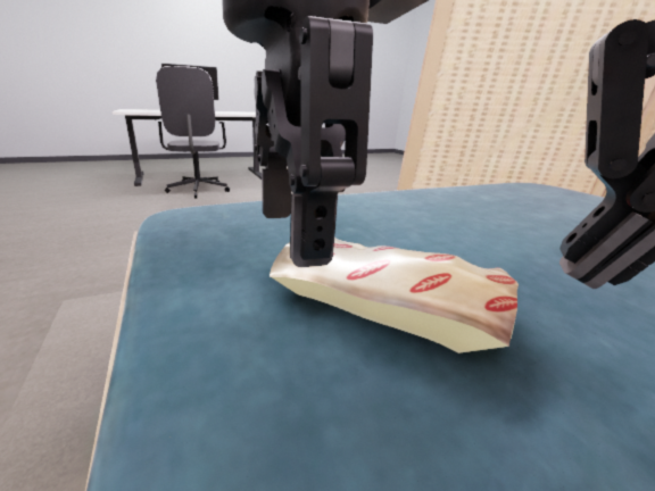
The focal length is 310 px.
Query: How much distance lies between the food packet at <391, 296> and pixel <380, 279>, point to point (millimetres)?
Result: ~15 millimeters
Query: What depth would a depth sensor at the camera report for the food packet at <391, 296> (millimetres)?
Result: About 186 millimeters from the camera.
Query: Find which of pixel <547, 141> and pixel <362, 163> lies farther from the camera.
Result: It would be pixel <547, 141>.
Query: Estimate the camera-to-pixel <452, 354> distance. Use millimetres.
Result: Roughly 183 millimeters.
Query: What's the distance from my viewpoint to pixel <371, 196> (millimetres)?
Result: Depth: 483 millimeters.
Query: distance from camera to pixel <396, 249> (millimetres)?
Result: 228 millimeters, roughly.
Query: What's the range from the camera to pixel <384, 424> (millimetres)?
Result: 138 millimeters or so.
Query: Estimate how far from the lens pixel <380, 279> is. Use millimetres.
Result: 198 millimeters, roughly.
